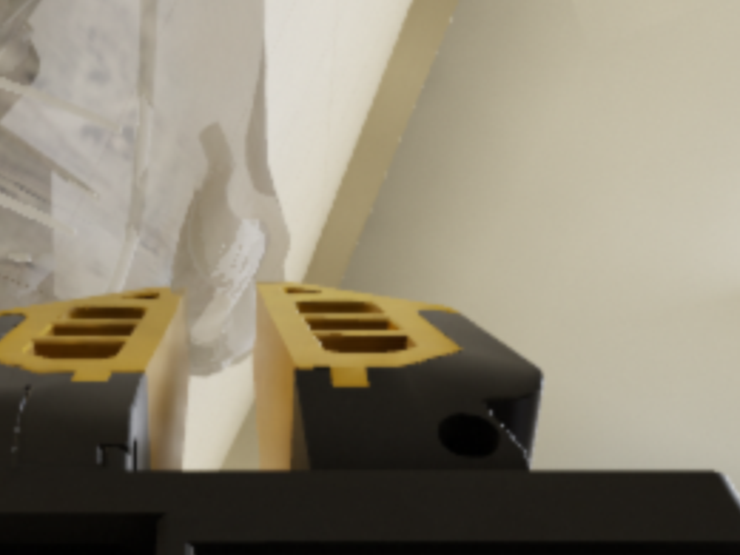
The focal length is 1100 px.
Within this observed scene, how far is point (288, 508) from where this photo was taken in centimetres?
9.0

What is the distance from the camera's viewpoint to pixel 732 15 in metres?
1.955

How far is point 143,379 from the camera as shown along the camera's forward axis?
0.110 metres

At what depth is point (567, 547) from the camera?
9.0 cm

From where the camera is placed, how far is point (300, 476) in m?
0.094

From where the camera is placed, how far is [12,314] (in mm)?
143
